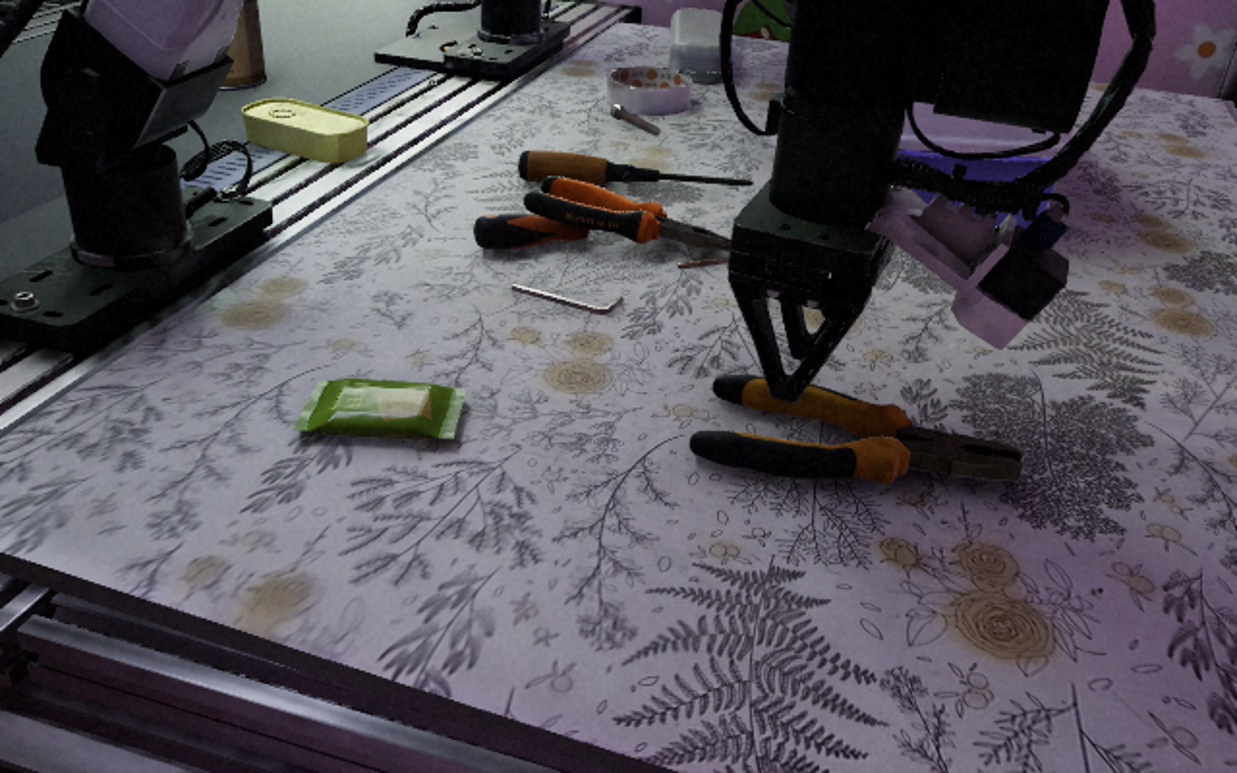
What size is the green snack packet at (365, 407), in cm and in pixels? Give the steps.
Real size ≈ 8.0 cm
Edges: (305, 404), (459, 413)
Size in the image = √((459 - 305)² + (413 - 404)²) = 154 px
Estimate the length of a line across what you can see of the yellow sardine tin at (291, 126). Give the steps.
Real size ≈ 10.1 cm
Edges: (243, 114), (366, 145)
Size in the image = √((366 - 243)² + (145 - 114)²) = 127 px
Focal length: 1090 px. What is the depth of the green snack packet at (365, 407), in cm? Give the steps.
Distance from the camera = focal length · real size / size in the image = 1090 · 8.0 / 154 = 56.6 cm
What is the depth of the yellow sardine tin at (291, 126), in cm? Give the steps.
Distance from the camera = focal length · real size / size in the image = 1090 · 10.1 / 127 = 86.7 cm
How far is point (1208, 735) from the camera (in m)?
0.41
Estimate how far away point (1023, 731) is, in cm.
41.1
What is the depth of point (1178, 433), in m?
0.60
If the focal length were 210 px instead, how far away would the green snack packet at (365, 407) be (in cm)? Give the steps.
Distance from the camera = focal length · real size / size in the image = 210 · 8.0 / 154 = 10.9 cm
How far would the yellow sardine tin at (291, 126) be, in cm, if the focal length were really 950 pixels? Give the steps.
Distance from the camera = focal length · real size / size in the image = 950 · 10.1 / 127 = 75.6 cm
